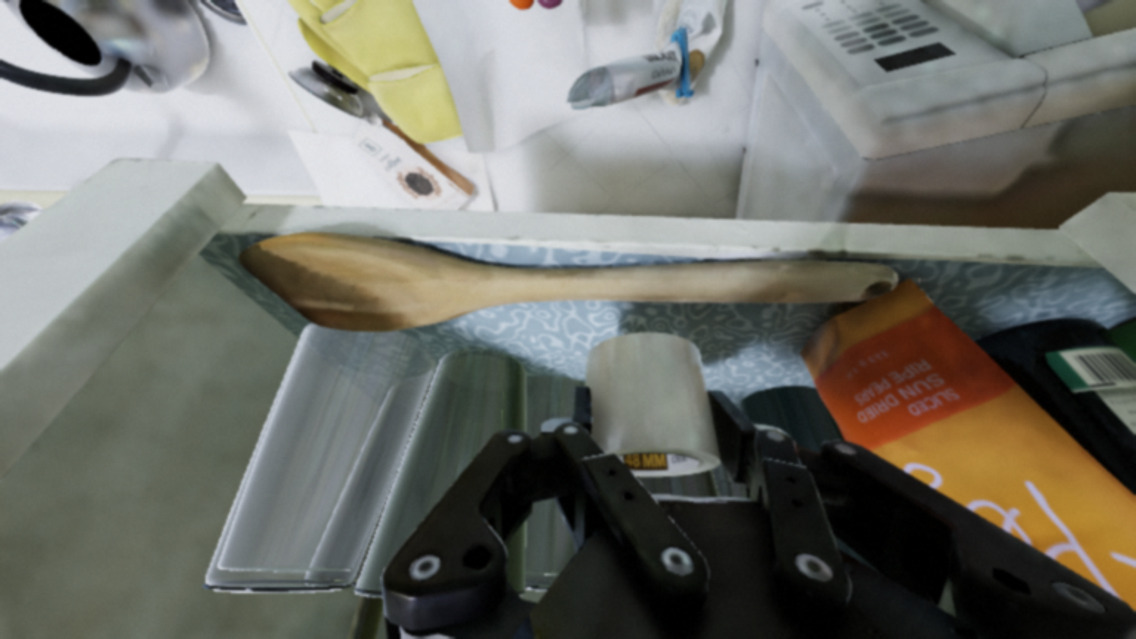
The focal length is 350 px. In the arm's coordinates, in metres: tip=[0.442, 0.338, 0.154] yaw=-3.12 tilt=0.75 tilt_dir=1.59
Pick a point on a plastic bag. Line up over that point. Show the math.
Plastic bag: pixel (675, 76)
Where the gripper would land: (633, 306)
Gap right in the picture ≈ 0.052 m
Gap up in the picture ≈ 0.028 m
Picture right, in the arm's axes = (cos(yaw), sin(yaw)) = (cos(-3.12), sin(-3.12)) = (-1.000, -0.022)
Picture up, in the arm's axes = (-sin(yaw), cos(yaw)) = (0.022, -1.000)
Move = gap right * picture right + gap up * picture up = 0.052 * (-1.000, -0.022) + 0.028 * (0.022, -1.000) = (-0.051, -0.029) m
Target = tip + move = (0.442, 0.338) + (-0.051, -0.029) = (0.391, 0.309) m
Length of the move = sqrt((-0.051)^2 + (-0.029)^2) = 0.059 m
Already lined up (within 0.02 m)? 0.059 >= 0.02, so no
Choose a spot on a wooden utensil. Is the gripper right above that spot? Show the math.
Wooden utensil: pixel (329, 264)
Where the gripper would land: (633, 306)
Gap right in the picture ≈ -0.150 m
Gap up in the picture ≈ 0.041 m
Picture right, in the arm's axes = (cos(yaw), sin(yaw)) = (cos(-3.12), sin(-3.12)) = (-1.000, -0.022)
Picture up, in the arm's axes = (-sin(yaw), cos(yaw)) = (0.022, -1.000)
Move = gap right * picture right + gap up * picture up = -0.150 * (-1.000, -0.022) + 0.041 * (0.022, -1.000) = (0.151, -0.038) m
Target = tip + move = (0.442, 0.338) + (0.151, -0.038) = (0.593, 0.300) m
Length of the move = sqrt(0.151^2 + (-0.038)^2) = 0.156 m
Lined up (within 0.02 m)? 0.156 >= 0.02, so no
